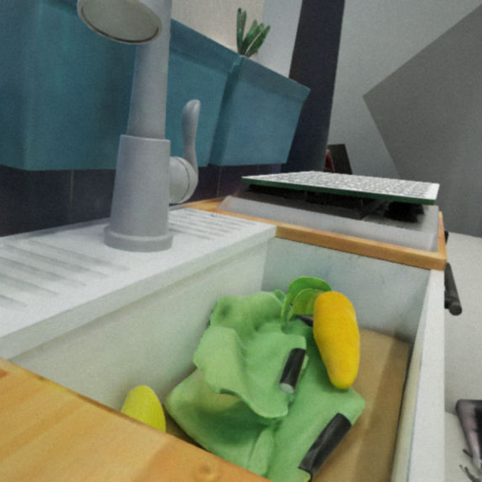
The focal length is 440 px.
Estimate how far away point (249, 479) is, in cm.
11.1
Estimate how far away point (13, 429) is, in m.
0.12
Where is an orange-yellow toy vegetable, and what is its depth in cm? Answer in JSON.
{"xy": [339, 319], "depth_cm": 33.5}
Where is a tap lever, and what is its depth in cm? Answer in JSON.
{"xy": [192, 120], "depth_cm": 33.8}
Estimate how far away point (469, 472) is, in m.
0.94
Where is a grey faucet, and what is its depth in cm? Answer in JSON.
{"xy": [150, 28], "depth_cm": 20.1}
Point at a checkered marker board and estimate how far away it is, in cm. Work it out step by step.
Position in the image: (423, 194)
Endpoints: (261, 175), (436, 194)
Size in the image = sqrt((436 - 261)^2 + (194 - 175)^2) = 176 px
Actual size: about 19.7 cm
Distance from the camera = focal length * actual size / size in the image = 440 * 19.7 / 176 = 49.2 cm
